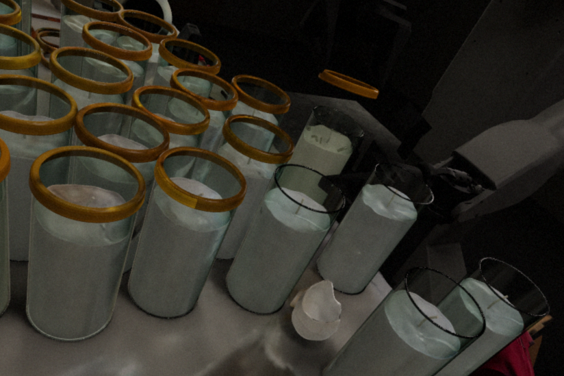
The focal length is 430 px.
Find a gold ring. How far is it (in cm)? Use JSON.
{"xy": [348, 83], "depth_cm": 48.9}
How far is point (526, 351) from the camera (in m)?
0.607
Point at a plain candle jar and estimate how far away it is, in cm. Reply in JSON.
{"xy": [427, 319], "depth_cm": 30.8}
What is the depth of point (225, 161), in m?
0.363
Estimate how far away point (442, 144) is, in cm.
95.7
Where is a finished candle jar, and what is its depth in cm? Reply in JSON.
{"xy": [100, 204], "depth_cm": 32.2}
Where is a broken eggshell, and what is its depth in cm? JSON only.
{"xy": [317, 303], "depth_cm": 46.3}
